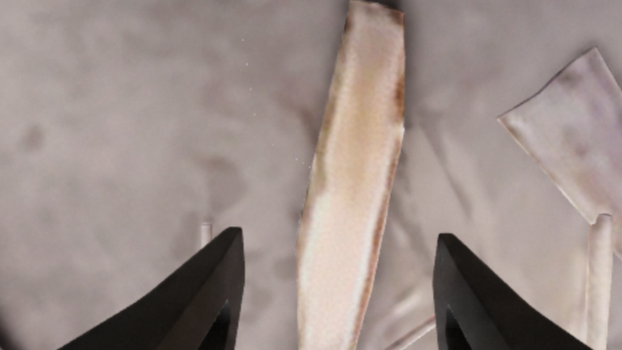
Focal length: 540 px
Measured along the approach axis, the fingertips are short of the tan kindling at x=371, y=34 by 5.2 centimeters.
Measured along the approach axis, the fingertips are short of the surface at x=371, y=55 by 5.0 centimeters.
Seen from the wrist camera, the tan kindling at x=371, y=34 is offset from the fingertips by 0.8 centimeters to the right.
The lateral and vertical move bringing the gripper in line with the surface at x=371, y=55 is 0.8 centimeters to the right and 2.5 centimeters up.
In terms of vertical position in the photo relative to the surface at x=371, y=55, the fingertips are further down.
